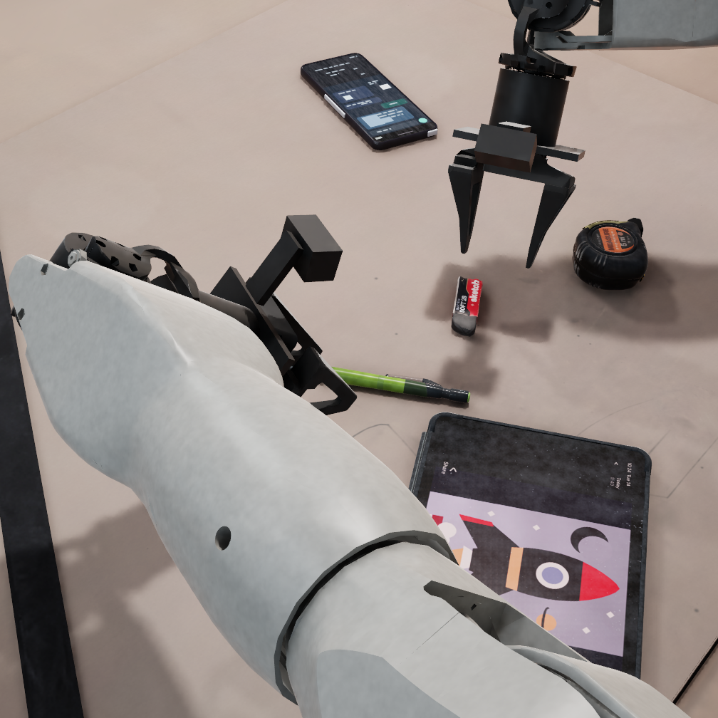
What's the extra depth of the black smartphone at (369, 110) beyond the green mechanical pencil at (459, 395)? 0.304 m
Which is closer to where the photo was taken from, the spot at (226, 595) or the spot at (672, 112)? the spot at (226, 595)
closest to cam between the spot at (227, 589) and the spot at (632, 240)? the spot at (227, 589)
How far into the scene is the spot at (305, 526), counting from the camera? 0.489 m
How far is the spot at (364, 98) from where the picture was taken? 1.253 m
